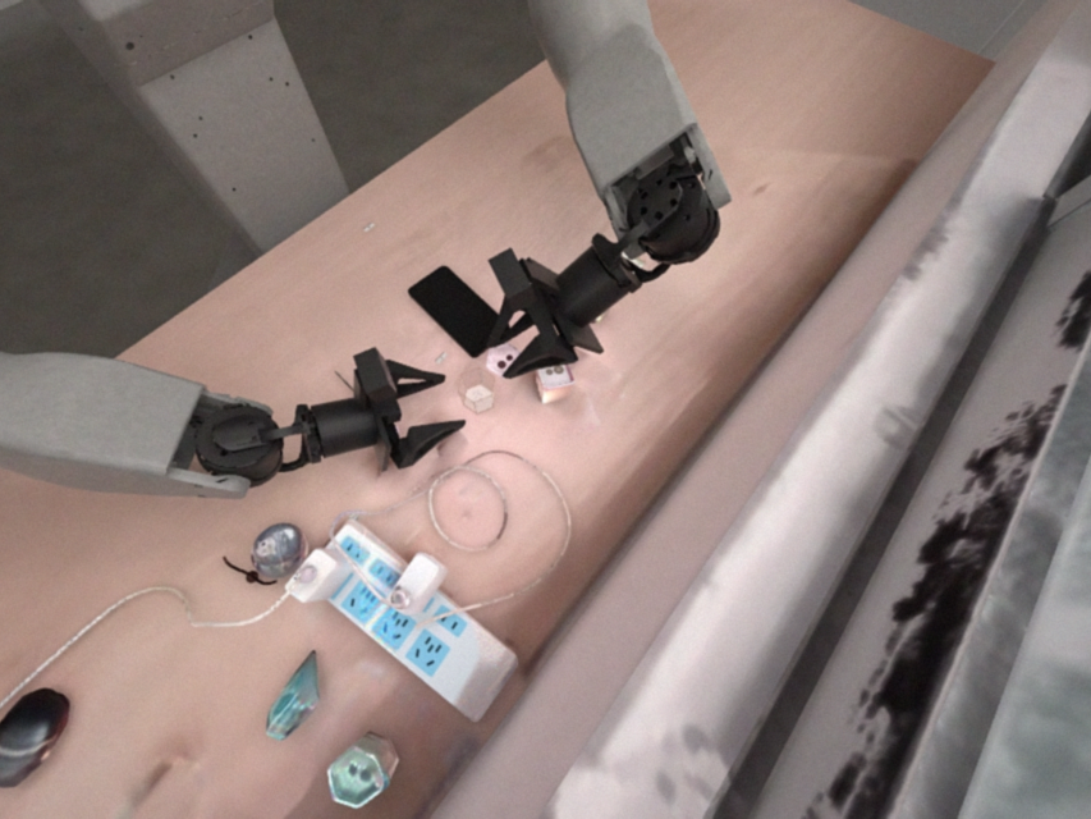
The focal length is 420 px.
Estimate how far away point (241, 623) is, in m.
0.344
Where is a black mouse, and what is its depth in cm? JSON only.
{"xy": [14, 759], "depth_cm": 38.5}
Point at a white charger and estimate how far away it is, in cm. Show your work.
Pixel: (416, 593)
Endpoints: (399, 611), (435, 558)
Span in the image = sqrt((435 - 399)^2 + (611 - 558)^2) = 64 px
Physical span ≈ 5.8 cm
Depth = focal length * physical span / span in the image = 420 * 5.8 / 64 = 38.1 cm
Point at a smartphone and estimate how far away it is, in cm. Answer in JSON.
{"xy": [458, 318], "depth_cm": 57.9}
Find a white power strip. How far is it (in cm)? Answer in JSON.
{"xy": [464, 654], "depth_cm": 41.2}
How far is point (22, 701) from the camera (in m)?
0.403
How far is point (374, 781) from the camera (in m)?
0.358
